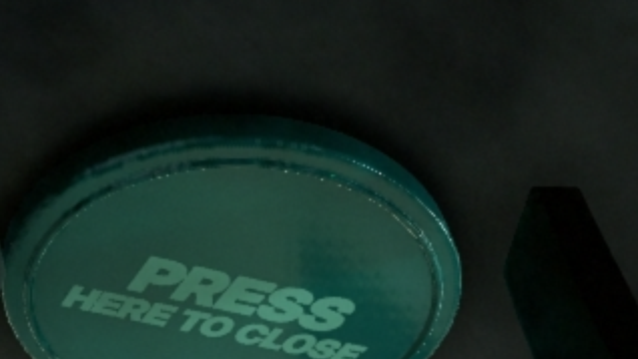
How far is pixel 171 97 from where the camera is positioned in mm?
140

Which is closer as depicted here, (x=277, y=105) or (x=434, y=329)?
(x=277, y=105)

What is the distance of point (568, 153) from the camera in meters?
0.158

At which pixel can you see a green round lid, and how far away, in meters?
[203, 323], 0.171 meters

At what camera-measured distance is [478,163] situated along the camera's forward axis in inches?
6.20

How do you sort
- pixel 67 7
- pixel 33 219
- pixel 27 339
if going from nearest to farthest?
pixel 67 7 → pixel 33 219 → pixel 27 339

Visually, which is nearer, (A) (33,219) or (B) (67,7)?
(B) (67,7)

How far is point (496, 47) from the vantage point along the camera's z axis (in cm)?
14.0

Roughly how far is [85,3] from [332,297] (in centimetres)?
7.5

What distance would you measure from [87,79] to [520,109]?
0.235 feet

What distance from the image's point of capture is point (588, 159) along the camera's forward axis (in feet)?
0.523

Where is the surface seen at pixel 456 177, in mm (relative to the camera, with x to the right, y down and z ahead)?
(24, -1, 159)

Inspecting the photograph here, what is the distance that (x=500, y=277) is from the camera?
0.591 ft

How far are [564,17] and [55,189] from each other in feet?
0.283

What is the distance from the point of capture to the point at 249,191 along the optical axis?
147 millimetres

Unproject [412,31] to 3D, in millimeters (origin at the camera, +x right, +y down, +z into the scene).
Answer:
(14, -23, 136)

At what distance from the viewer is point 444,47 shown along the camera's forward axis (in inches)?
5.47

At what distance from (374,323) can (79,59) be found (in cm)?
8.0
